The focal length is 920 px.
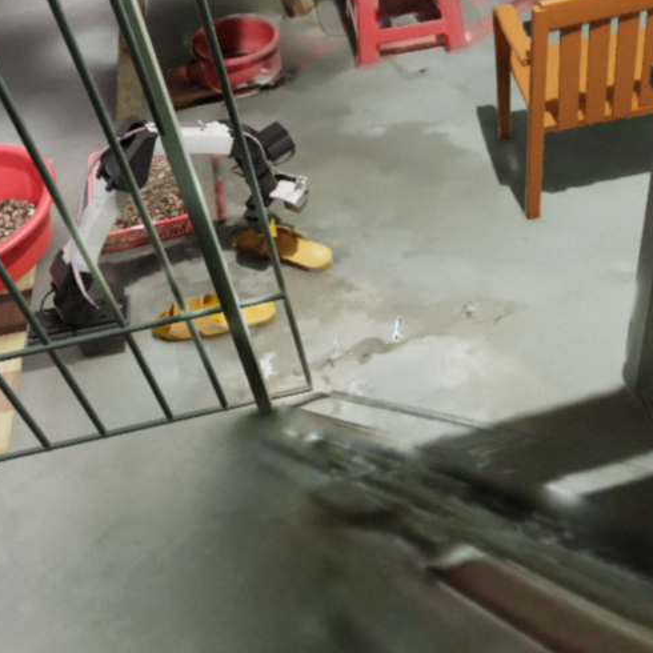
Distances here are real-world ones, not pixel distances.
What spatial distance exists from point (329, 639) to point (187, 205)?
29.52 inches

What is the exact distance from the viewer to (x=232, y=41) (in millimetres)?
2717

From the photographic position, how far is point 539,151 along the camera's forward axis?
1.98 m

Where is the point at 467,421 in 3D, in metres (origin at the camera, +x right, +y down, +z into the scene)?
(0.276, 0.182, 1.817)

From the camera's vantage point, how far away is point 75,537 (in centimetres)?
180.3

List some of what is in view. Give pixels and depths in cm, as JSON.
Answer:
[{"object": "orange chair", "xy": [599, 69], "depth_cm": 186.0}]

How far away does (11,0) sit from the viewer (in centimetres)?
320.2

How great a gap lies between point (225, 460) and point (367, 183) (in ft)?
2.69

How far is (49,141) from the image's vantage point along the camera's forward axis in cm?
262.1

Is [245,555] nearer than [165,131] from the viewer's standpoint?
No

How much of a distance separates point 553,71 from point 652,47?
288mm

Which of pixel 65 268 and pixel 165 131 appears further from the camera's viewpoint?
pixel 65 268

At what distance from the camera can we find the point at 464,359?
191.3cm

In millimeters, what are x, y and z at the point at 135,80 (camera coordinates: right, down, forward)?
(-522, -674, 2500)

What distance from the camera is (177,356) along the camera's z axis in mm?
2041

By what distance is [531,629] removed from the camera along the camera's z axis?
5.087 ft

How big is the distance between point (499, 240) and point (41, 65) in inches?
64.28
